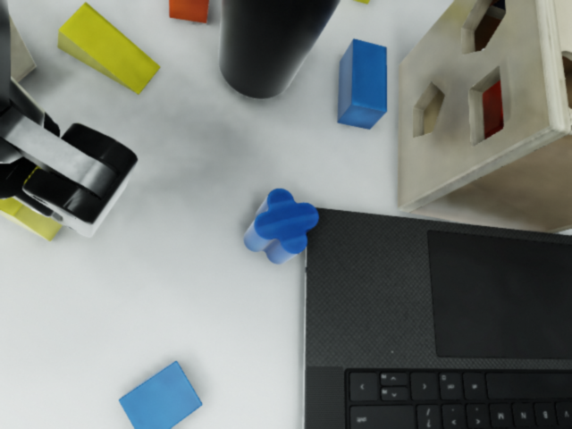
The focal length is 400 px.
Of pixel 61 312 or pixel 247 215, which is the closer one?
pixel 61 312

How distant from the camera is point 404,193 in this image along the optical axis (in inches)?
12.39

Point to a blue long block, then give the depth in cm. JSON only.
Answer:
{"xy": [363, 93], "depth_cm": 30.6}

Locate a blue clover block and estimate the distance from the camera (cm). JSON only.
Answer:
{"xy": [282, 228], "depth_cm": 24.8}

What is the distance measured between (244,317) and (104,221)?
0.365 feet

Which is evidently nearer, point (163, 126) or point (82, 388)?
point (82, 388)

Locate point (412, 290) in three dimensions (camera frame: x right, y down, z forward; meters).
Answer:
(0.091, 0.055, 0.290)

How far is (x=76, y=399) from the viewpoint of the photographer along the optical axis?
0.760 ft

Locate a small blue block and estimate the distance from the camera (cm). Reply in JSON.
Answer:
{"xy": [149, 399], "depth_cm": 22.4}

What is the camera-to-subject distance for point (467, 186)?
26.3cm

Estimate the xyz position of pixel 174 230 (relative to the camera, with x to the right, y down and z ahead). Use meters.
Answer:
(-0.075, 0.011, 0.272)

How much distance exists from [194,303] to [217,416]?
7.0 centimetres

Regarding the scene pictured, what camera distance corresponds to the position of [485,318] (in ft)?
0.983

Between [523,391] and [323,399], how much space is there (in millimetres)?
153

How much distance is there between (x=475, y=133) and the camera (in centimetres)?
24.9

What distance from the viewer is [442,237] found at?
0.309 meters

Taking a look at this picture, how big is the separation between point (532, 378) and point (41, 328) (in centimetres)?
33.4

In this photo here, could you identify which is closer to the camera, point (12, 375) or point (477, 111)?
point (12, 375)

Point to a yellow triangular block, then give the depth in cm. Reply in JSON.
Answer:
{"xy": [104, 45], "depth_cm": 27.8}

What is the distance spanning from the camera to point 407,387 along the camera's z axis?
27.1cm

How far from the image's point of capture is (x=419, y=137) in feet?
1.005
